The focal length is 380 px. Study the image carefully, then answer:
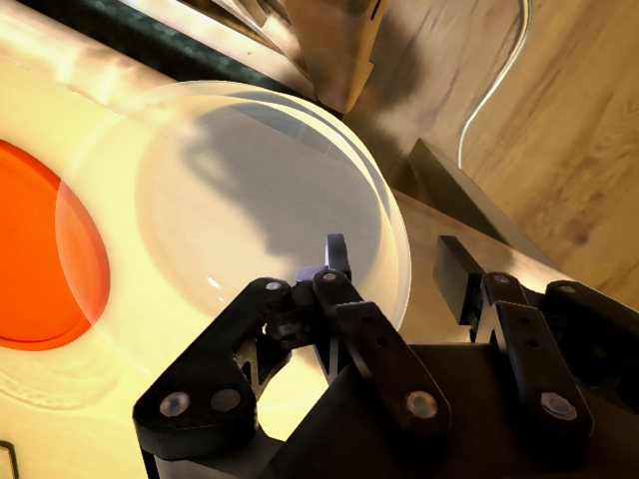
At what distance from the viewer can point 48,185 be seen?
0.226 m

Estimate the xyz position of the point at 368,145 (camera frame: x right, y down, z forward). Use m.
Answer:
(0.124, -0.237, 0.963)

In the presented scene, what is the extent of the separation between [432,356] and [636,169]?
43.50 inches

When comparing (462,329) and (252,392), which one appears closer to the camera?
(252,392)

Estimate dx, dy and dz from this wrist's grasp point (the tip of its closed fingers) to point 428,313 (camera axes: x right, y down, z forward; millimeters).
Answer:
(37, 41, 67)

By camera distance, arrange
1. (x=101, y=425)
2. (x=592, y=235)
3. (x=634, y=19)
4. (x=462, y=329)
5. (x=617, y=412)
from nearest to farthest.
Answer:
(x=617, y=412), (x=462, y=329), (x=101, y=425), (x=634, y=19), (x=592, y=235)

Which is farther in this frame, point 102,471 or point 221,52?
point 221,52

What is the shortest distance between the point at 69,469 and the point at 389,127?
86.3 centimetres

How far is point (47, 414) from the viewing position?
324 mm

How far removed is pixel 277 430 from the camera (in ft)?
0.972

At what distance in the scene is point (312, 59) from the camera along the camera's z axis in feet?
0.642

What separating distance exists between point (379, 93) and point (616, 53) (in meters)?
0.505

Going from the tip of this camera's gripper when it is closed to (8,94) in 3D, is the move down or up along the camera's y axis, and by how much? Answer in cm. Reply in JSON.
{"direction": "up", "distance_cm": 8.8}

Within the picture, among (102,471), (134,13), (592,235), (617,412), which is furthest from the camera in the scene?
(592,235)

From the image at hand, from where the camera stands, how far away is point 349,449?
70mm

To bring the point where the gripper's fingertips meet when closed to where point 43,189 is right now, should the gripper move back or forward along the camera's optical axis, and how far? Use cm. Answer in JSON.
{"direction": "forward", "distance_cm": 5.6}

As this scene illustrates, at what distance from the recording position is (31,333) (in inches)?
10.99

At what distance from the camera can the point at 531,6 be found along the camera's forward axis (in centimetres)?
80.2

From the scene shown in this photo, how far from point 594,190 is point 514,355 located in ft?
3.510

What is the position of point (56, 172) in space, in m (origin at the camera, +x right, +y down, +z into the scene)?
(-0.160, -0.041, 0.233)

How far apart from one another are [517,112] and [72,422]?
3.239 feet

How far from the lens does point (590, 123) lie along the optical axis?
880mm

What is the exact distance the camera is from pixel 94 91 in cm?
21.1

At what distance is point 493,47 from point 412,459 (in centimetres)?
97.8

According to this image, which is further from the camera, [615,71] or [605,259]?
[605,259]

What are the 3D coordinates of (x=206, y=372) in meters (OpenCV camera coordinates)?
(-0.025, 0.029, 0.084)

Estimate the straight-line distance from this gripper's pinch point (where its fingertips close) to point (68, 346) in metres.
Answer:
0.262
